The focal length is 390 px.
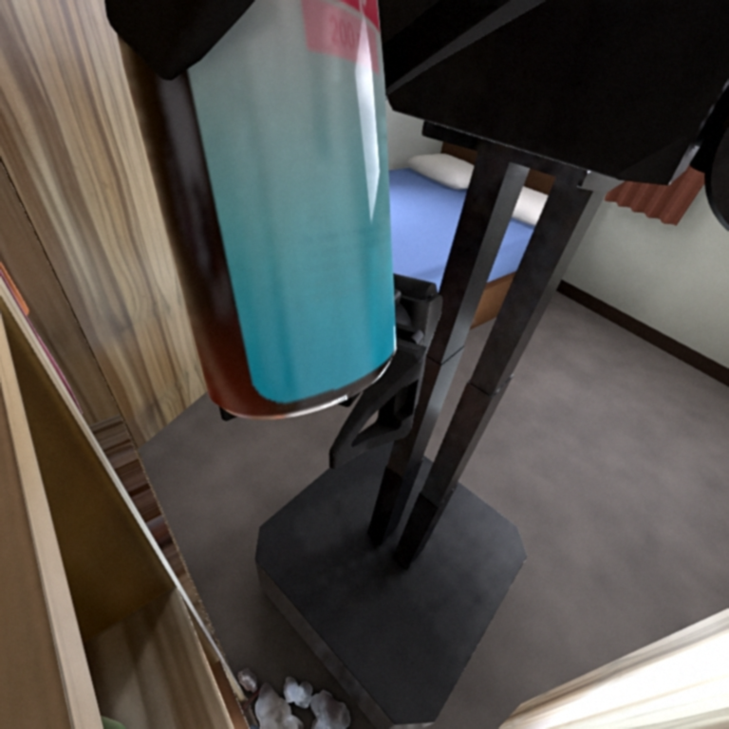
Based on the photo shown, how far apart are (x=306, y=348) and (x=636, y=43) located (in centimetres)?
29.7

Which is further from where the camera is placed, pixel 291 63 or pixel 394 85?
pixel 394 85

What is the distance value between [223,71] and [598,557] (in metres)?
1.763

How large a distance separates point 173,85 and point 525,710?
127.8cm

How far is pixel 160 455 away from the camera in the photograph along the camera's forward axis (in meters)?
1.508

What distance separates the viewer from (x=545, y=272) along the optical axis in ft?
1.507

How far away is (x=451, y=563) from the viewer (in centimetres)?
108.8

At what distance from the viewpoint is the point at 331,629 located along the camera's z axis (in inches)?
37.06

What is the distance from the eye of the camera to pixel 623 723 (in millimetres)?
472

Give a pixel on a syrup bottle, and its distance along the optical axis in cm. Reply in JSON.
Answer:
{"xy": [289, 341], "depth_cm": 8.7}

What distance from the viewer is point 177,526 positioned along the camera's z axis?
1321 millimetres

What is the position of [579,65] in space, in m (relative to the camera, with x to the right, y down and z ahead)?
(0.141, -0.196, 0.257)

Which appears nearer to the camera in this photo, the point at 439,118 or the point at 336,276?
the point at 336,276

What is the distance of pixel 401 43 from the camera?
0.106 m

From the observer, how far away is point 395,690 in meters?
0.871

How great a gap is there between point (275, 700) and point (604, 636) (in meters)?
1.003

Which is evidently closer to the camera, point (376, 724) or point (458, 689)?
point (376, 724)

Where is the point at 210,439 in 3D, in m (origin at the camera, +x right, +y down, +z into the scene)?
(-0.625, 0.306, 1.583)
